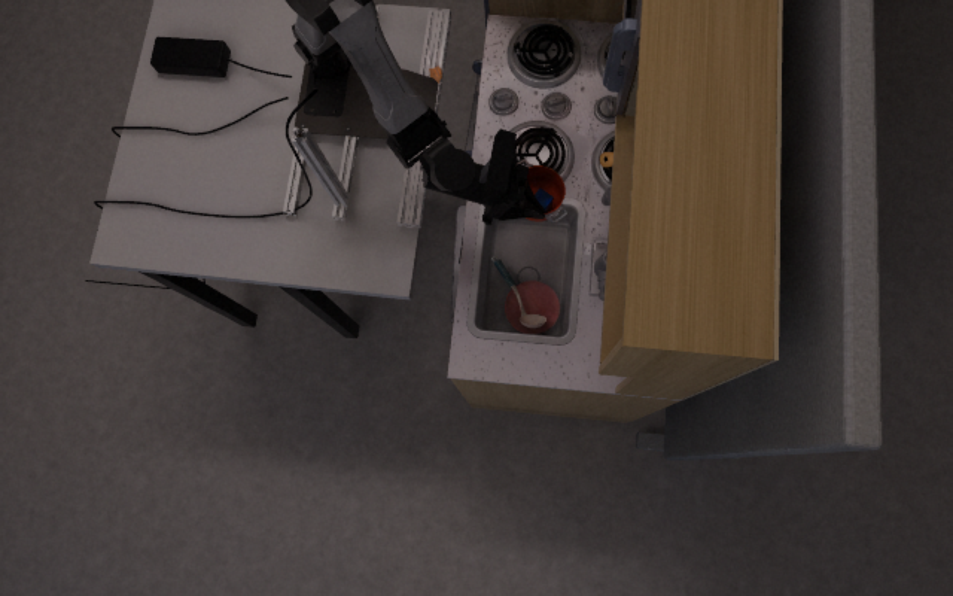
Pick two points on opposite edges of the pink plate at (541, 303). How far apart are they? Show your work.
Actual span ~ 9.7 cm
Edge pixels: (505, 307), (559, 307)
Span in the image = 559 - 505 = 54 px
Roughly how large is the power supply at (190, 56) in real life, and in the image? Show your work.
Actual span ~ 13.3 cm
Edge pixels: (152, 54), (226, 59)
Span in the image = sqrt((226 - 152)**2 + (59 - 54)**2) = 74 px
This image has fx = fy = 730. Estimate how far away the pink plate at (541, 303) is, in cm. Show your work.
Depth = focal length * actual span / span in the image = 730 * 9.7 / 54 = 131.1 cm
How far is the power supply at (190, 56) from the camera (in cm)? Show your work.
Depth = focal length * actual span / span in the image = 730 * 13.3 / 74 = 131.2 cm
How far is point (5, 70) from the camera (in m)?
2.103
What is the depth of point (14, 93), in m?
2.085
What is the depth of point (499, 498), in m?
1.758
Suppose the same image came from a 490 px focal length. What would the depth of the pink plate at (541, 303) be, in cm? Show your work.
Depth = focal length * actual span / span in the image = 490 * 9.7 / 54 = 88.0 cm
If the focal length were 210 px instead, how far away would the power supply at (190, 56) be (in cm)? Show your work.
Depth = focal length * actual span / span in the image = 210 * 13.3 / 74 = 37.7 cm
